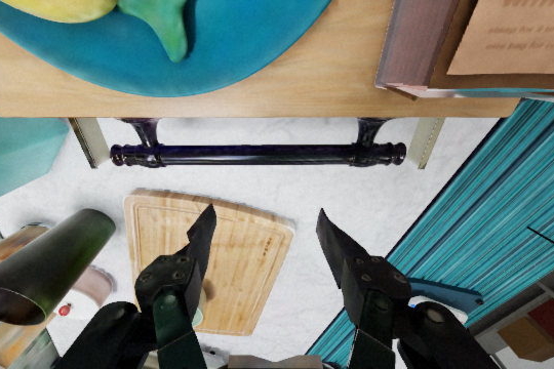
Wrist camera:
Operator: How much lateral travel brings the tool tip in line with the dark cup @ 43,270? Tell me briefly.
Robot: About 11 in left, I think.
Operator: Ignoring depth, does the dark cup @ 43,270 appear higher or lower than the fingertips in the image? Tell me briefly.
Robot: The dark cup @ 43,270 is lower in the image.
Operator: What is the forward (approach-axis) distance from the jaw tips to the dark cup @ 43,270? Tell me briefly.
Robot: 2 in in the pointing direction.
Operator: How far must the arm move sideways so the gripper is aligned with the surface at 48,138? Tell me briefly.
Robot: For the surface at 48,138: 11 in left.
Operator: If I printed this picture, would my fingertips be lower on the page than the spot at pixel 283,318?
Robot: No.
